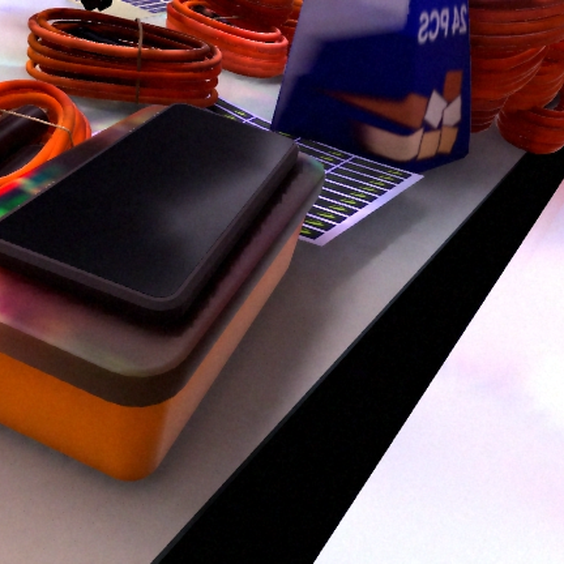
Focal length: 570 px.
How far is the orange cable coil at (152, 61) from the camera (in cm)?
42.5
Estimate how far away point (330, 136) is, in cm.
44.5
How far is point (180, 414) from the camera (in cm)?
21.1
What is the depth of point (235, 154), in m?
0.259
